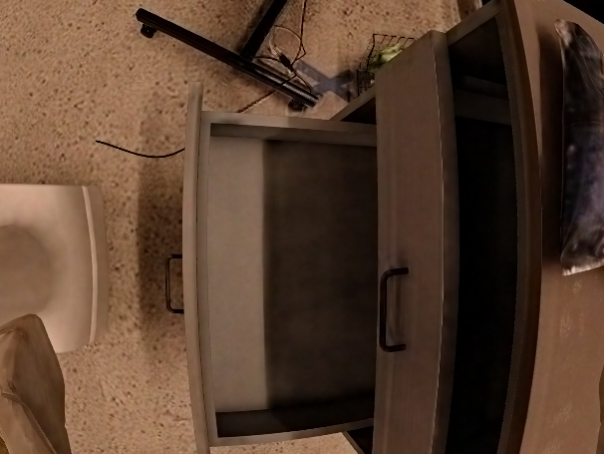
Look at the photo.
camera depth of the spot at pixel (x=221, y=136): 0.610m
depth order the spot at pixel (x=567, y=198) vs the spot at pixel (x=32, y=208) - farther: the spot at pixel (x=32, y=208)
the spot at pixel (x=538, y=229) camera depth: 0.223m
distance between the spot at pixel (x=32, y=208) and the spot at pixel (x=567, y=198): 0.823m
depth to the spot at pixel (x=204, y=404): 0.526m
